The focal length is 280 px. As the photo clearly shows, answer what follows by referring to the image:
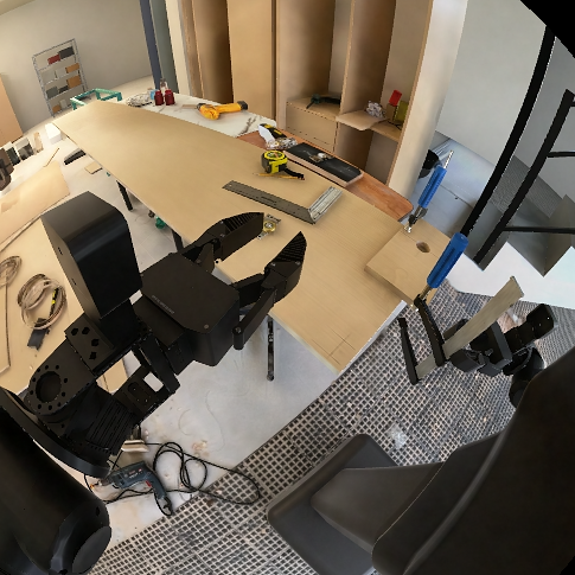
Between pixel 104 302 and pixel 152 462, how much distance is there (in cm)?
117.9

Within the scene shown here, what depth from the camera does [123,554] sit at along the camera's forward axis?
627 millimetres

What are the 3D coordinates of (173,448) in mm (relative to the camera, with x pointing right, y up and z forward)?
(-456, -664, 948)

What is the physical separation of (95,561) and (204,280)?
23.3cm

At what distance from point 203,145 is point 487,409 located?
183.7 centimetres

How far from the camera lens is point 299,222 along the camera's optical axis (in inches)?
23.72

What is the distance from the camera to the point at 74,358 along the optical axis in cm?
12.5

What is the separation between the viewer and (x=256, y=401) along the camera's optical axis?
3.682 ft

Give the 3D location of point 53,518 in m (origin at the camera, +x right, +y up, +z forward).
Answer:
(-0.127, -0.129, 0.076)

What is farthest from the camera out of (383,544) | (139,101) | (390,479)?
(139,101)

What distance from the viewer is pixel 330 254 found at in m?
0.55

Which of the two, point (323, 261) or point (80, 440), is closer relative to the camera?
point (80, 440)

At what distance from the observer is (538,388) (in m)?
0.19

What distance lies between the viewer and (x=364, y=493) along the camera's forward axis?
1.486 feet

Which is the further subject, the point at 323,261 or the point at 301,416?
the point at 301,416

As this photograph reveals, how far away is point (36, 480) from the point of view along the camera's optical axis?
0.294ft

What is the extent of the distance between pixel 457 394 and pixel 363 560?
3.137 ft
